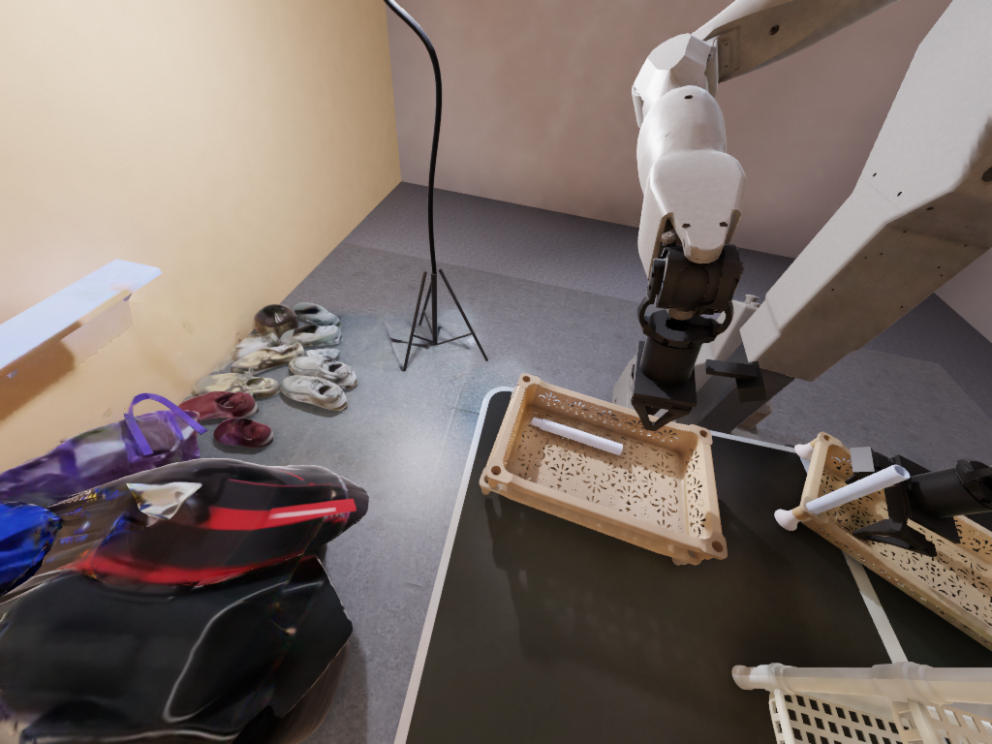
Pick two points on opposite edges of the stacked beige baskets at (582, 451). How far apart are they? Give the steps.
Real size ≈ 31.5 cm
Edge pixels: (503, 424), (717, 499)
Apparent size = √((717 - 503)² + (499 - 424)²) = 227 px
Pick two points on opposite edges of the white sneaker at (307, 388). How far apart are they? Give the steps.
Real size ≈ 29.6 cm
Edge pixels: (281, 381), (346, 399)
Apparent size = √((346 - 281)² + (399 - 381)²) = 67 px
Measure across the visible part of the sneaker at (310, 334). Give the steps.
Real size ≈ 27.2 cm
Edge pixels: (280, 337), (340, 333)
Apparent size = √((340 - 280)² + (337 - 333)²) = 60 px
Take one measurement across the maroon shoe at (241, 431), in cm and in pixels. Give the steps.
Real size ≈ 20.6 cm
Edge pixels: (216, 428), (273, 435)
Apparent size = √((273 - 216)² + (435 - 428)²) = 57 px
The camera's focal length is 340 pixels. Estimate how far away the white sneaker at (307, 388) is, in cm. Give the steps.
Distance from the camera = focal length · real size / apparent size = 340 · 29.6 / 67 = 150.2 cm
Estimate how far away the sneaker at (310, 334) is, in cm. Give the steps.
Distance from the camera = focal length · real size / apparent size = 340 · 27.2 / 60 = 154.1 cm
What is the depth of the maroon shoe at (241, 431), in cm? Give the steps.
Distance from the camera = focal length · real size / apparent size = 340 · 20.6 / 57 = 122.9 cm
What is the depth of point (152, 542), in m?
0.634
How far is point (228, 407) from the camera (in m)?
1.319
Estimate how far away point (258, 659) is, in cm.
58.1
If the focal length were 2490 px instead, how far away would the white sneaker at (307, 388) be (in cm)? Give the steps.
Distance from the camera = focal length · real size / apparent size = 2490 · 29.6 / 67 = 1100.1 cm
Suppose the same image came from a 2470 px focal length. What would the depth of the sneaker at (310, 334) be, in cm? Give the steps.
Distance from the camera = focal length · real size / apparent size = 2470 · 27.2 / 60 = 1119.7 cm
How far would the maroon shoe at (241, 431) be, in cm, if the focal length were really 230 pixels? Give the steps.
Distance from the camera = focal length · real size / apparent size = 230 · 20.6 / 57 = 83.1 cm
